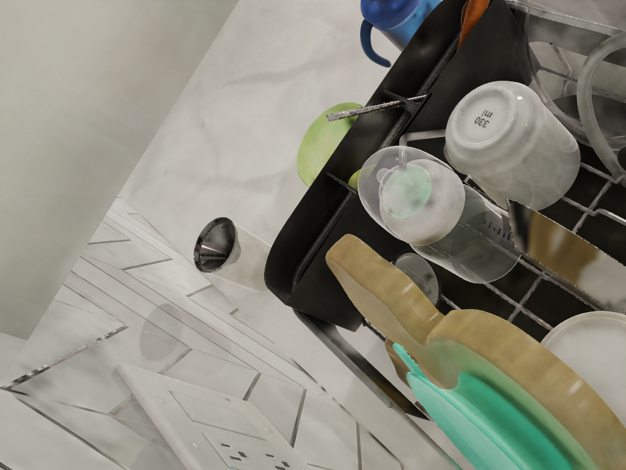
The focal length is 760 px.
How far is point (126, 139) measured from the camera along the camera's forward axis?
429 millimetres

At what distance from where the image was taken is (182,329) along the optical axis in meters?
0.668

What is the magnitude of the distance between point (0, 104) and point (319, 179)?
1.037 ft

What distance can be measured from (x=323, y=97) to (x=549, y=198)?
0.407 metres

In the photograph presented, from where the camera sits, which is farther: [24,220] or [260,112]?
[260,112]

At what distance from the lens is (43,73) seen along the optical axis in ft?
1.273

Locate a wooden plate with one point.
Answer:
(444, 357)

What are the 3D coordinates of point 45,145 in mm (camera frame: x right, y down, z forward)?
(-142, -47, 404)

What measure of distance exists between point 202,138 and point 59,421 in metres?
0.745

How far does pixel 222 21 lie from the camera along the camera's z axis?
1.422 feet

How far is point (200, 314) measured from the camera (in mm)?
760

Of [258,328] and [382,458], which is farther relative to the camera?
[258,328]

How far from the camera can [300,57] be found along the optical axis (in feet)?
3.294

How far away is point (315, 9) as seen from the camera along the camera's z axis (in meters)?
1.023

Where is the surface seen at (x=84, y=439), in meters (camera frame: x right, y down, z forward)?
(-0.113, 0.100, 0.373)

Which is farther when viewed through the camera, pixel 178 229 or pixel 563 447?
pixel 178 229

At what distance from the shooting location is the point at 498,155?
1.835 feet

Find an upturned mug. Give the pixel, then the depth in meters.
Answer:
(515,133), 0.555 meters

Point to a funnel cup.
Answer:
(224, 244)

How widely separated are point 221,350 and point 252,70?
51.1 cm
